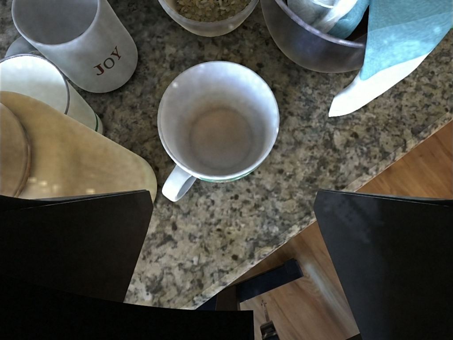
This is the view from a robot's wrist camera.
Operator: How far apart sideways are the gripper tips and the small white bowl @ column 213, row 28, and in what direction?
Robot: left: 1.8cm
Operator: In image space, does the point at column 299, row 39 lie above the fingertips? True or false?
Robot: true
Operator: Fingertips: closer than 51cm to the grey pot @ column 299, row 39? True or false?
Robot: true
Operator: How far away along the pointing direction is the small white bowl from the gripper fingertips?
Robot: 25.8cm
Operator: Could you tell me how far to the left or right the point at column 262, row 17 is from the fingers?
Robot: right: 4.6cm
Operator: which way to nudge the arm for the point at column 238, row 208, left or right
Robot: right
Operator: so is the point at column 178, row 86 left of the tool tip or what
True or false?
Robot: true
